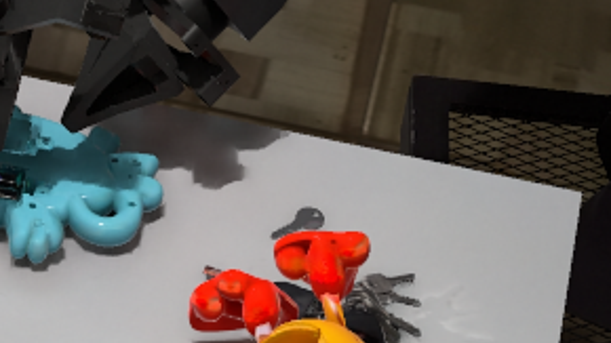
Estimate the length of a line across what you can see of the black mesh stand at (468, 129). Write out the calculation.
Physical span ≈ 14.3 cm
Edge pixels: (402, 122), (577, 141)
Apparent span = √((577 − 402)² + (141 − 122)²) = 176 px
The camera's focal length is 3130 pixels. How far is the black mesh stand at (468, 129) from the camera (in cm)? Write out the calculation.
Depth = focal length × physical span / apparent span = 3130 × 14.3 / 176 = 254.3 cm
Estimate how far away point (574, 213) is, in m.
2.081
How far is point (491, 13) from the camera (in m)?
3.629
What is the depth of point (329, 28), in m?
3.589
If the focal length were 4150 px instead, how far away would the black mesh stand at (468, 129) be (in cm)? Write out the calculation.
Depth = focal length × physical span / apparent span = 4150 × 14.3 / 176 = 337.2 cm
